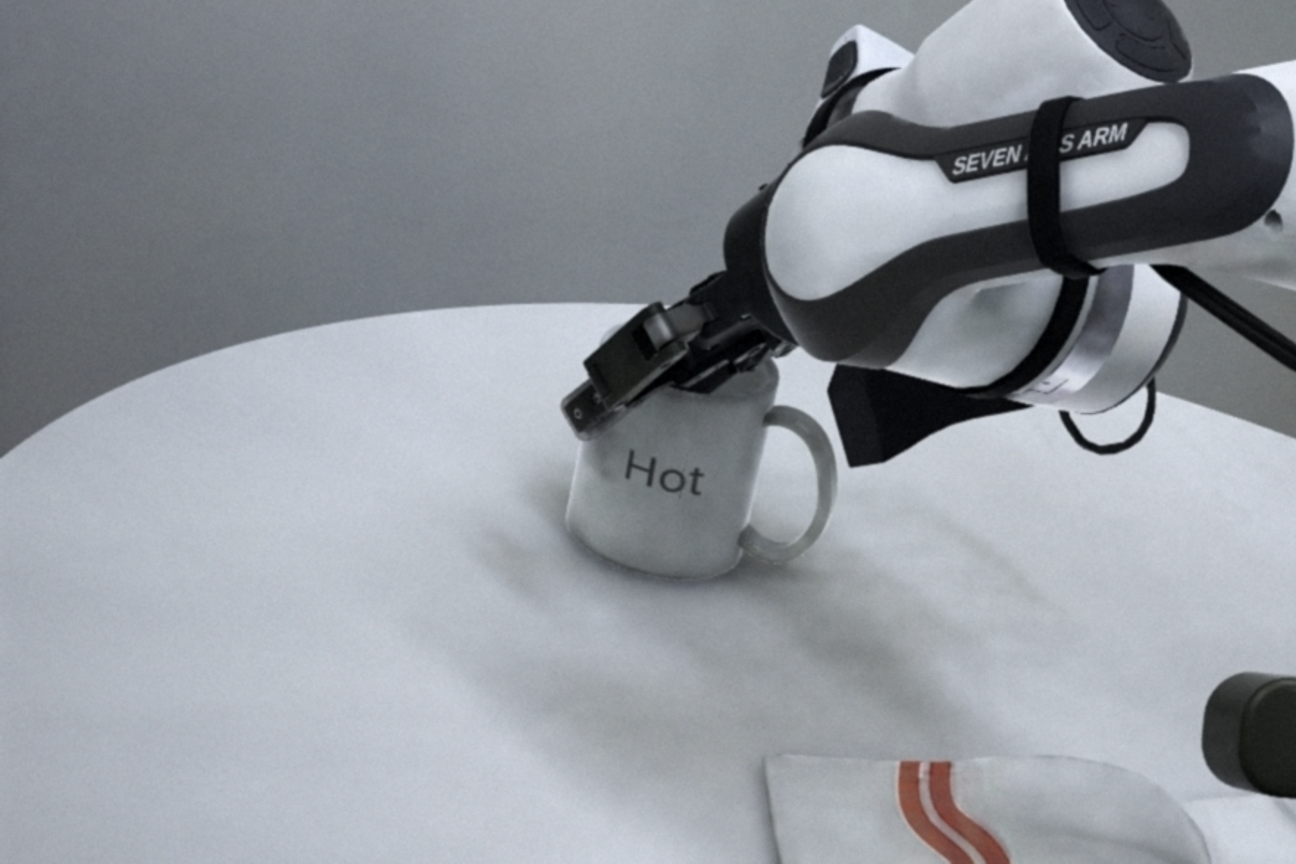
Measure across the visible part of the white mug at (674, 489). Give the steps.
Actual size: about 13.0 cm
Opposite edges: (565, 521), (831, 445)
Size in the image = sqrt((831 - 565)^2 + (521 - 445)^2) = 277 px
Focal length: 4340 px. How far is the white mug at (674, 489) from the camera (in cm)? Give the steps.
Depth = focal length * actual size / size in the image = 4340 * 13.0 / 277 = 203.7 cm
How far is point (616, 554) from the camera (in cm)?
199.0
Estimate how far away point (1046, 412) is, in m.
2.249
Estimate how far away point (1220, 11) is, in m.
2.830
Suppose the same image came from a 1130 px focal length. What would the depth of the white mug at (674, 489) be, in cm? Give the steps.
Depth = focal length * actual size / size in the image = 1130 * 13.0 / 277 = 53.0 cm
